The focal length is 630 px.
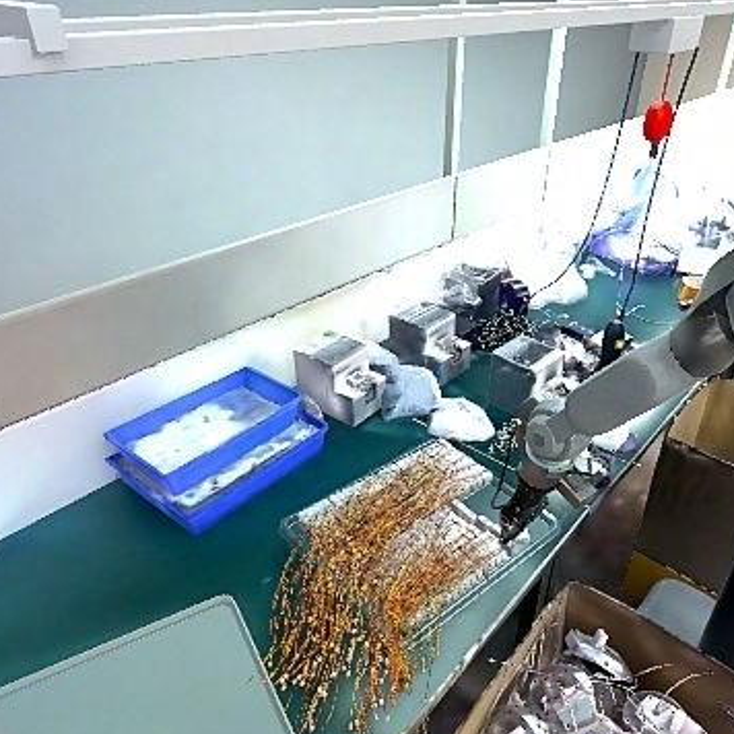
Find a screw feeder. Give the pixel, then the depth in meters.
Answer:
(330, 384), 1.468 meters

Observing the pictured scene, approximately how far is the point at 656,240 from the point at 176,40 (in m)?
2.08

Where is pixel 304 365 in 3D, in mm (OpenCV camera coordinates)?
(-145, -1, 1505)

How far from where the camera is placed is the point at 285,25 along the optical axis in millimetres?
531

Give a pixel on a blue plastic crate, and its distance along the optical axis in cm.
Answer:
(248, 415), 140.4 cm

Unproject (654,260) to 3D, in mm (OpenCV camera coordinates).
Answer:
(1019, -375, 2176)

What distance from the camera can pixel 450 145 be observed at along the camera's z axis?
1.77m

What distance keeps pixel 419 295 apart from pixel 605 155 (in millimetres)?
1130

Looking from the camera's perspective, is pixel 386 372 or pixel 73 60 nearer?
pixel 73 60

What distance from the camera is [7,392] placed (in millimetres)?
1136

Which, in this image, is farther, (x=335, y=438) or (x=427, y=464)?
(x=335, y=438)

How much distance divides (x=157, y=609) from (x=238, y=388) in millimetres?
560

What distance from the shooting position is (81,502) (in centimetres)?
129.6

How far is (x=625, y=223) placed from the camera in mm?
2339

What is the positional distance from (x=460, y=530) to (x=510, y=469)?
0.815 ft

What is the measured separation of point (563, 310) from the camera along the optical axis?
1979 millimetres

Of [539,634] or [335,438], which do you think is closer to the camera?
[539,634]

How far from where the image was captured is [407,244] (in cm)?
176.4

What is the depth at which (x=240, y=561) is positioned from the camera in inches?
45.09
